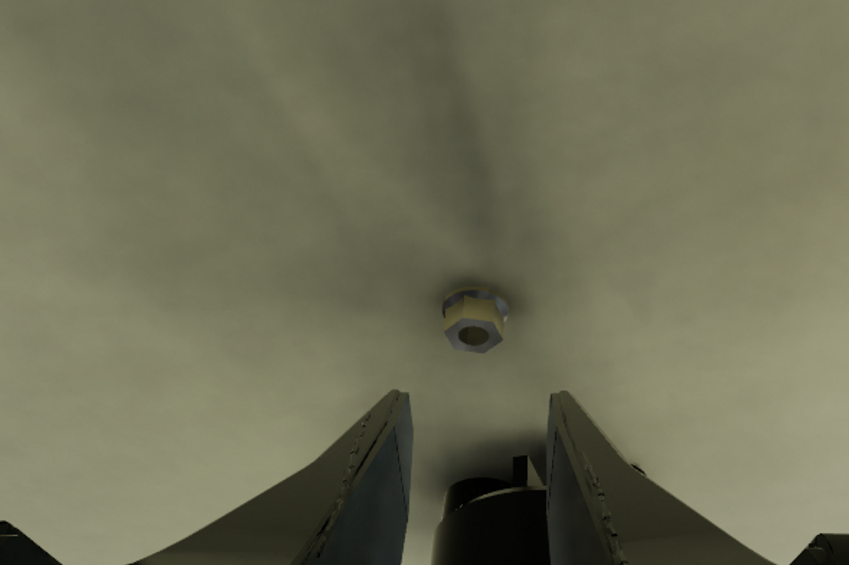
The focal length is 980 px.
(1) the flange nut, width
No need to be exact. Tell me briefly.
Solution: The flange nut: about 0.01 m.
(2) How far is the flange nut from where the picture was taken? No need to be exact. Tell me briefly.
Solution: Its depth is about 0.16 m.
